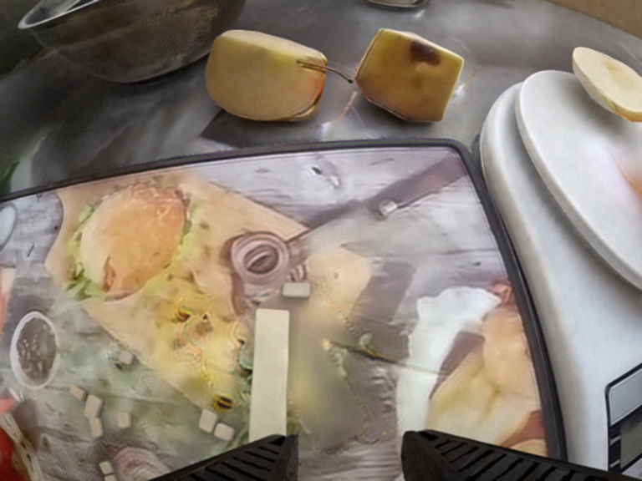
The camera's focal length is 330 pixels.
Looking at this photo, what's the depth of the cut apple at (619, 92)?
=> ~10.9 centimetres
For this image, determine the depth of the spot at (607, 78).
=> ~11.4 centimetres
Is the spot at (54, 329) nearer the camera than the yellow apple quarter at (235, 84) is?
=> yes
